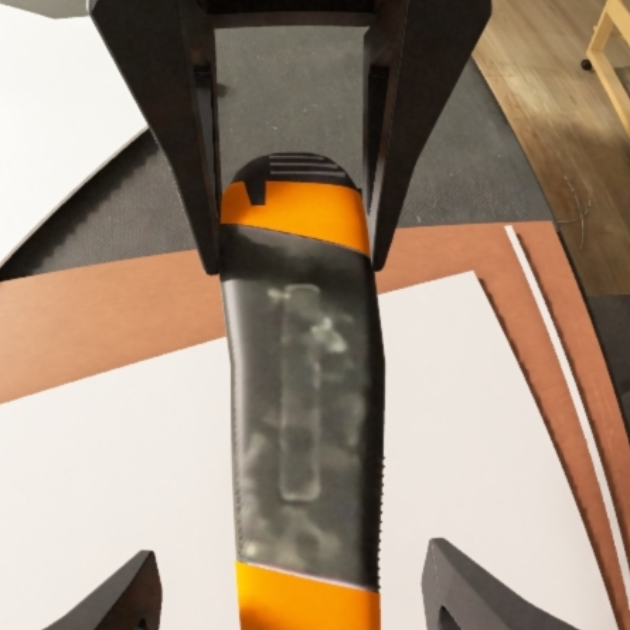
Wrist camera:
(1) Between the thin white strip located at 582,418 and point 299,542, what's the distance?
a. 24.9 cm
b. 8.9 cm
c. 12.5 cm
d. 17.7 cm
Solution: d
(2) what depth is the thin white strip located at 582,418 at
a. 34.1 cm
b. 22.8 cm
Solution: b
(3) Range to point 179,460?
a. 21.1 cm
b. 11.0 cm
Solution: a
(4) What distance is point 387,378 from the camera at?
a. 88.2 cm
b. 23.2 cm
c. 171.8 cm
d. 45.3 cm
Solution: b
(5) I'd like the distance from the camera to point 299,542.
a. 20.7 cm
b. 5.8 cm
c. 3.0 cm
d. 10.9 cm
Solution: d
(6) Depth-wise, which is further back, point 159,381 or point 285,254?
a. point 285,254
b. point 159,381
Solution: b
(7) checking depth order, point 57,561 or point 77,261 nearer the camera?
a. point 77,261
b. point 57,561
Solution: b
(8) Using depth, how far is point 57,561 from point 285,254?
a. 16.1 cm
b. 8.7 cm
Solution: a
